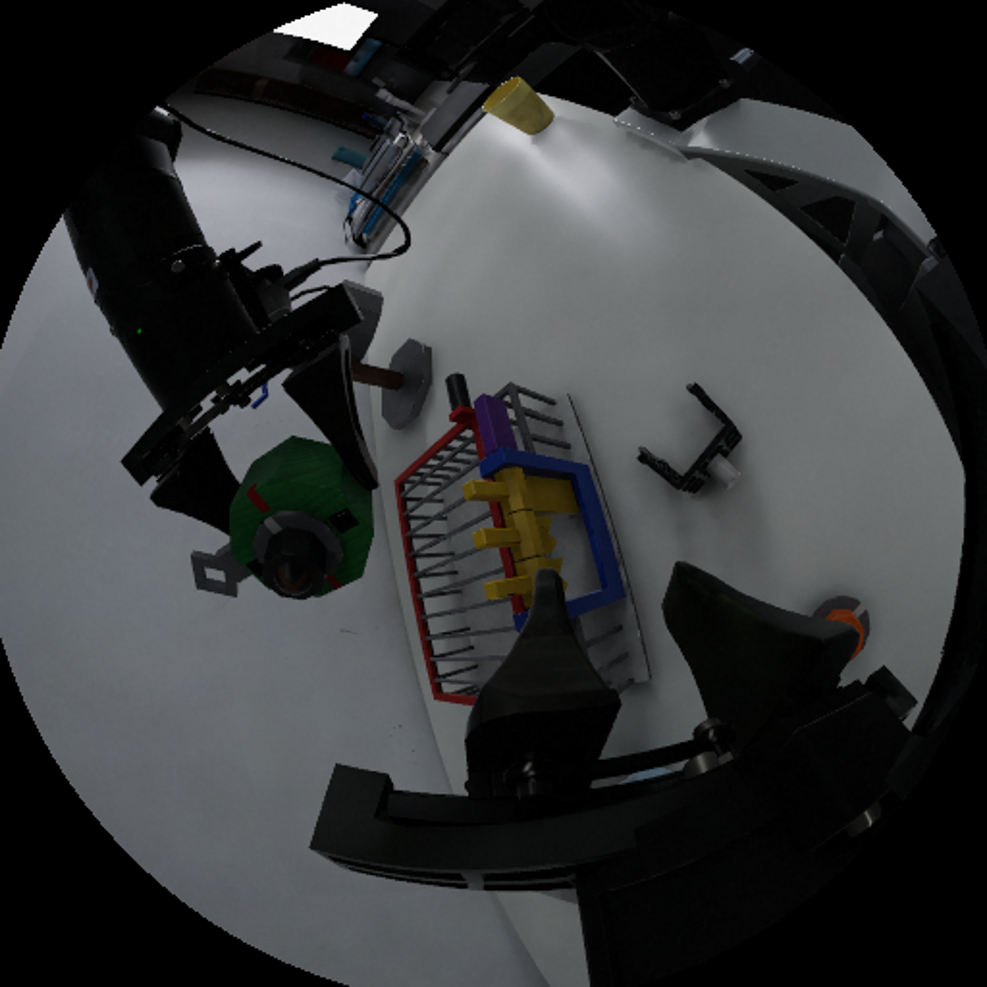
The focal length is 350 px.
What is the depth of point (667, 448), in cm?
22.2
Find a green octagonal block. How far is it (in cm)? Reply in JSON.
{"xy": [322, 477], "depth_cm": 13.4}
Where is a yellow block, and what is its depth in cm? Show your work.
Location: (531, 540)
Opposite edges: (509, 515), (520, 560)
Size in the image = √((520 - 509)² + (560 - 515)²) = 46 px
Actual size ≈ 2.6 cm
Depth = focal length · actual size / size in the image = 350 · 2.6 / 46 = 19.8 cm
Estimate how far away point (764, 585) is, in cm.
16.6
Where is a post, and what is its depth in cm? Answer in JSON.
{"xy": [403, 390], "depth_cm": 47.9}
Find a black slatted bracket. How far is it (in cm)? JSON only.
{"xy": [718, 452], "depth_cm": 17.2}
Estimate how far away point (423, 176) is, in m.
0.601
